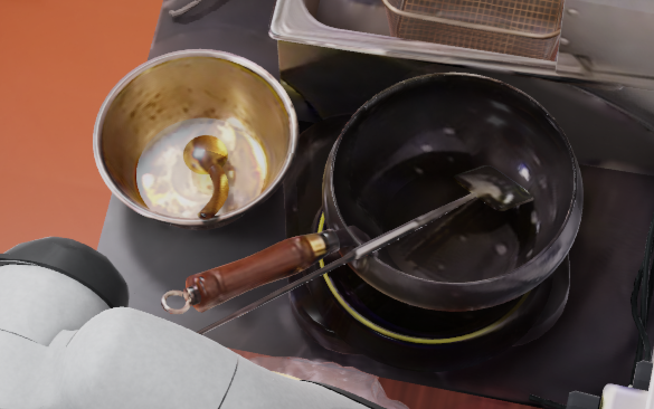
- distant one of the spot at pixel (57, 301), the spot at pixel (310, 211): the spot at pixel (310, 211)
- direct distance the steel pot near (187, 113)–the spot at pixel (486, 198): 38 cm
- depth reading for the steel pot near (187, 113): 249 cm
